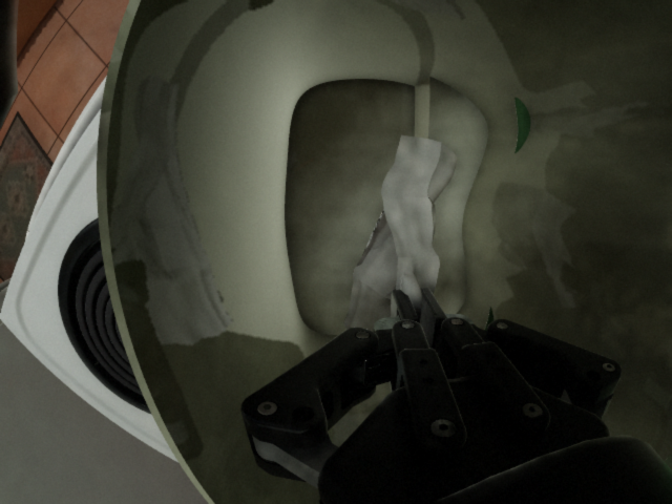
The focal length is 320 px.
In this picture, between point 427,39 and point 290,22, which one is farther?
point 427,39

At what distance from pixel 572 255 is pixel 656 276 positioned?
48mm

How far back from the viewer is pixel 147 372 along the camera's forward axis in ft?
0.162

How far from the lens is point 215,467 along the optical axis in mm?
74

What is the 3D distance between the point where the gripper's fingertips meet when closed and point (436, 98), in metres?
0.133

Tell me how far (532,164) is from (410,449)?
16.8 cm

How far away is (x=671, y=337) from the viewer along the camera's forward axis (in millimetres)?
73

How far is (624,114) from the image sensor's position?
0.091 m

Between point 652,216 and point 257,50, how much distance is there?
0.160 metres

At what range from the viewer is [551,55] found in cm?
9.8

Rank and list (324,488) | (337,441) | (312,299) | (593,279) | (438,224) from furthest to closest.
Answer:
(312,299)
(438,224)
(337,441)
(593,279)
(324,488)

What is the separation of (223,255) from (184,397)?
46mm

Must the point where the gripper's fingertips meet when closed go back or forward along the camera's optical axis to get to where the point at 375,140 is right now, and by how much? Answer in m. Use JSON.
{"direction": "forward", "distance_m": 0.053}

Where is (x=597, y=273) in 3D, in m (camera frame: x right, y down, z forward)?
(0.122, 0.010, 0.113)

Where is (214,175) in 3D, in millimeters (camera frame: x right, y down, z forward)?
(-33, -20, 80)

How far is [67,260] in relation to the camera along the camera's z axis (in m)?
0.217

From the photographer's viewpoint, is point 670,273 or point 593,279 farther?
point 593,279

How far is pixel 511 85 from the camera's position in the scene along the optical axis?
14.2 cm

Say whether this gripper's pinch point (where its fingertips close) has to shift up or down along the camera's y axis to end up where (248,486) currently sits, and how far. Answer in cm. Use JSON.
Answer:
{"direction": "down", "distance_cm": 5.9}

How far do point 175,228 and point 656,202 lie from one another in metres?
0.170

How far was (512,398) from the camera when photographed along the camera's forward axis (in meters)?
0.070

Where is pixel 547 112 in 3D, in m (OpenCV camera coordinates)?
(0.116, -0.077, 0.137)

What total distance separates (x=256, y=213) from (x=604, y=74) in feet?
0.549

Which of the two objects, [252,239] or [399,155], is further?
[399,155]

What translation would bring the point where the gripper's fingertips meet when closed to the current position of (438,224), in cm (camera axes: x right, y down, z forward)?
(3.4, -4.8, 5.3)

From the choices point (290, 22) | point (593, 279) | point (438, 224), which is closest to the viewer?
point (290, 22)

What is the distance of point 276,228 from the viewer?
0.647 feet
